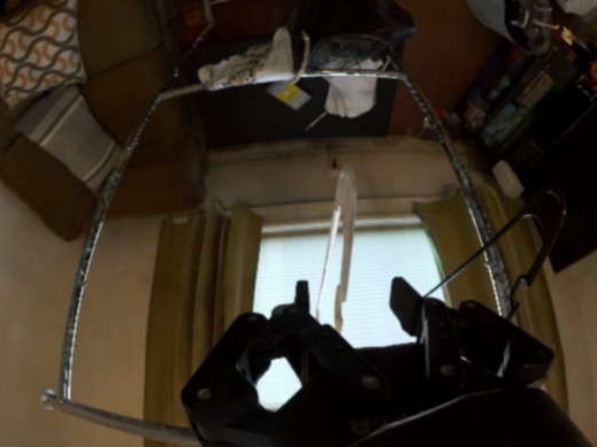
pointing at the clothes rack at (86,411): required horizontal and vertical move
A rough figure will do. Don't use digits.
Thirty-five centimetres left, twenty-two centimetres down
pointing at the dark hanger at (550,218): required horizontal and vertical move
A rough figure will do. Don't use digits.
Twenty-two centimetres right, five centimetres up
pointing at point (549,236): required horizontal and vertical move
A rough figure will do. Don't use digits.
Twenty-two centimetres right, four centimetres up
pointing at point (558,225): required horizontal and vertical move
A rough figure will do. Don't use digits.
Twenty-one centimetres right, five centimetres up
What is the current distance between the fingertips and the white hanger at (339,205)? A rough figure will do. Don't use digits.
Seven centimetres
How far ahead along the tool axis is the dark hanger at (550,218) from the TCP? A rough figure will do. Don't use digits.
Three centimetres
